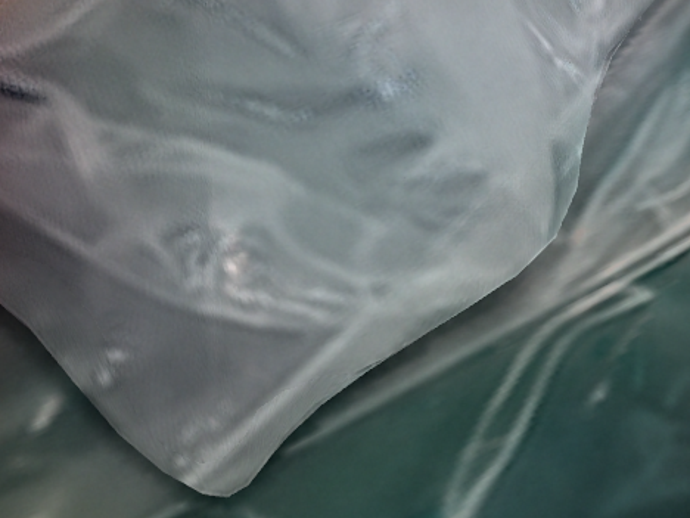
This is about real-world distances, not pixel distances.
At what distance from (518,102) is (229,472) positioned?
130 millimetres

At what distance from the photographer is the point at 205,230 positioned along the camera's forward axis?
31.4 centimetres

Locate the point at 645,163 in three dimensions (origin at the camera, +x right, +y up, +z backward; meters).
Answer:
(0.098, 0.031, -0.357)

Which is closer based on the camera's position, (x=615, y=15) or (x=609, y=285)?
(x=609, y=285)

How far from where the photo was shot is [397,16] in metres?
0.315

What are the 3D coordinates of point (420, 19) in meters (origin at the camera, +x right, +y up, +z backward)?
(0.022, 0.068, -0.315)

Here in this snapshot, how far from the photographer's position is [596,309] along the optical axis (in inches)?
12.75

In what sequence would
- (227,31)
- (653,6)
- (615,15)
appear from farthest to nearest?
1. (653,6)
2. (615,15)
3. (227,31)

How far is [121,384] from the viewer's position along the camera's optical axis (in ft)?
1.004

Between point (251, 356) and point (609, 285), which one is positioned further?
point (609, 285)

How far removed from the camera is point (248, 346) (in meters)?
0.308

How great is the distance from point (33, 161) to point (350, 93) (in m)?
0.097

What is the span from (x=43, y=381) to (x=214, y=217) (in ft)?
0.222

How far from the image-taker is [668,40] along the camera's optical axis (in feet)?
1.282

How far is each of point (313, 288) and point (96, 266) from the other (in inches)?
2.50

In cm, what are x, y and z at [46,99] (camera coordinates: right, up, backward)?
(-8.9, 4.7, -33.3)

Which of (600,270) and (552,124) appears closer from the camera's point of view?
(552,124)

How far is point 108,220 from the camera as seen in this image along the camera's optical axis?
1.060ft

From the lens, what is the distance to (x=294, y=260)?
31.4 cm

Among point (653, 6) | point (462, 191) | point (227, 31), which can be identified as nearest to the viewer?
point (462, 191)

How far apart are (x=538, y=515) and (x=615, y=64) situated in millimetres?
173

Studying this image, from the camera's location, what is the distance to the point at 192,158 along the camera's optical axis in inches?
12.57

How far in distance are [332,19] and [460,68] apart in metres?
0.040
